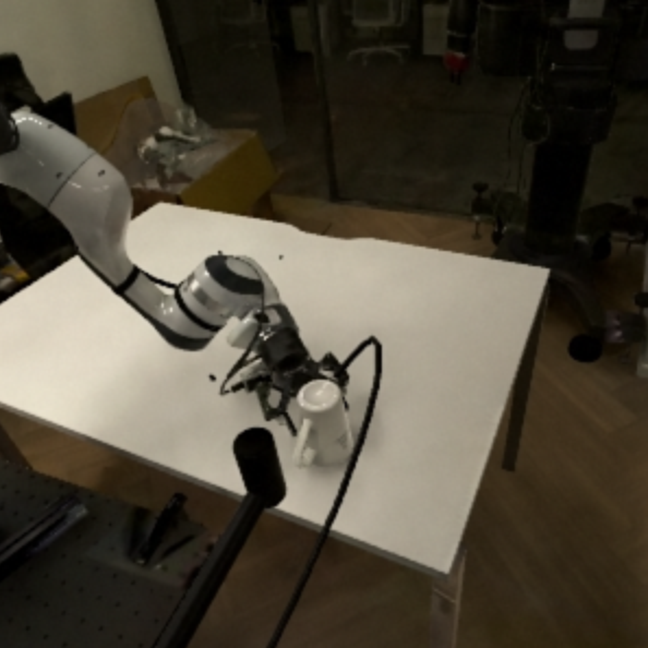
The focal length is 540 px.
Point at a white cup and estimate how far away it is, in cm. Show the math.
Location: (317, 446)
Opposite edges: (322, 379), (322, 466)
Span in pixels = 466 - 379 = 87 px
True span ≈ 14.4 cm
Depth = focal length × true span / span in pixels = 540 × 14.4 / 87 = 89.4 cm
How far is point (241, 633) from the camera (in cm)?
138.4
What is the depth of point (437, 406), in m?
0.97
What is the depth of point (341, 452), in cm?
87.2
